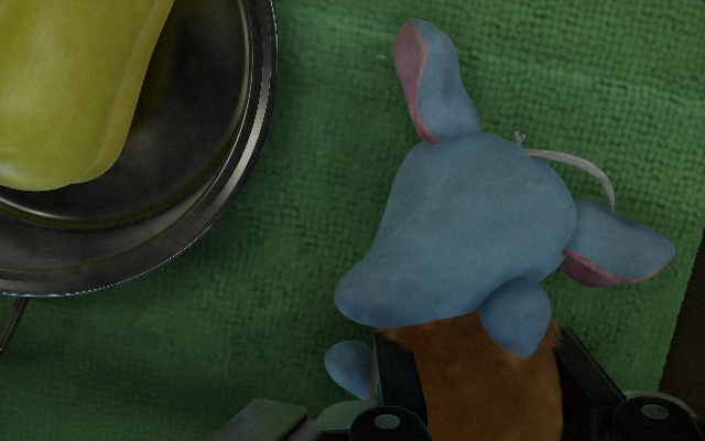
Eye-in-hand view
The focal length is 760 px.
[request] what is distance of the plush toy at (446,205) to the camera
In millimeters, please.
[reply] 142 mm
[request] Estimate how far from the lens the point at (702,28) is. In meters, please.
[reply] 0.176 m
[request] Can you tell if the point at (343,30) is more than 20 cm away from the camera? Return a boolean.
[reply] False
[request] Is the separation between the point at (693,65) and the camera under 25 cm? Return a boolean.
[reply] True
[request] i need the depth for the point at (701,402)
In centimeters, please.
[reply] 20.5 cm
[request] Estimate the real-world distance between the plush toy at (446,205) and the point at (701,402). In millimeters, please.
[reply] 112 mm
